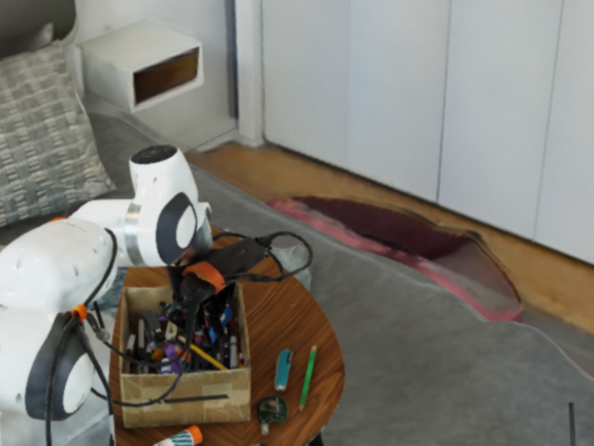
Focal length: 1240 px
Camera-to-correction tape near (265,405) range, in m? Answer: 1.96 meters
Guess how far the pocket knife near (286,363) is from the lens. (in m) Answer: 2.04 meters
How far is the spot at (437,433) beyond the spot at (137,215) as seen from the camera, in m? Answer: 0.95 meters
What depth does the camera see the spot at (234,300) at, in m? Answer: 2.10 meters
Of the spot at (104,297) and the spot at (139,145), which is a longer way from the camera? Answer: the spot at (139,145)
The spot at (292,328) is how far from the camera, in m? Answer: 2.16 meters
